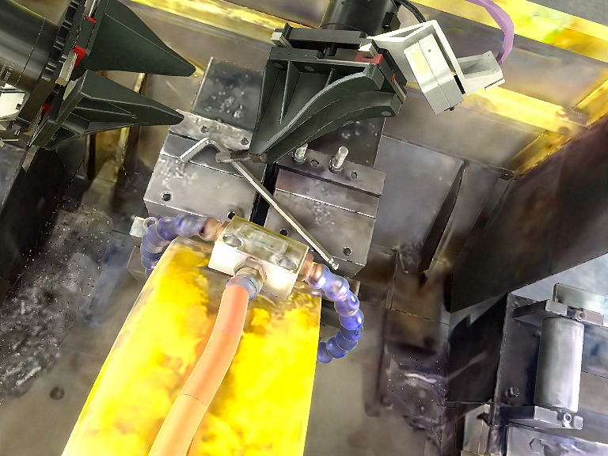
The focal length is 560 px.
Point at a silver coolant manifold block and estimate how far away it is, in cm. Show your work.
Pixel: (288, 252)
Opposite edges: (217, 239), (298, 273)
Span in pixels = sqrt((298 - 217)^2 + (273 - 239)^2) = 88 px
Actual span ≈ 5.0 cm
Distance = focal length * actual span / span in pixels = 560 * 5.0 / 88 = 31.8 cm
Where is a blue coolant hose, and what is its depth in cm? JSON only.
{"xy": [347, 308], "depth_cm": 34.9}
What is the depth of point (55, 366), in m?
0.85
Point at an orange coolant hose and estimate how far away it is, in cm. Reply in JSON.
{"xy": [168, 440], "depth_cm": 22.5}
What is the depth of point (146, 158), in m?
1.03
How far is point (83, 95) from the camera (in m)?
0.39
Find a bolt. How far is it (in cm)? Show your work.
Pixel: (233, 158)
Opposite edges: (215, 156), (268, 155)
Span in pixels = sqrt((268 - 215)^2 + (156 - 155)^2) = 53 px
Actual span ≈ 4.8 cm
Distance = focal length * actual span / span in pixels = 560 * 4.8 / 53 = 50.7 cm
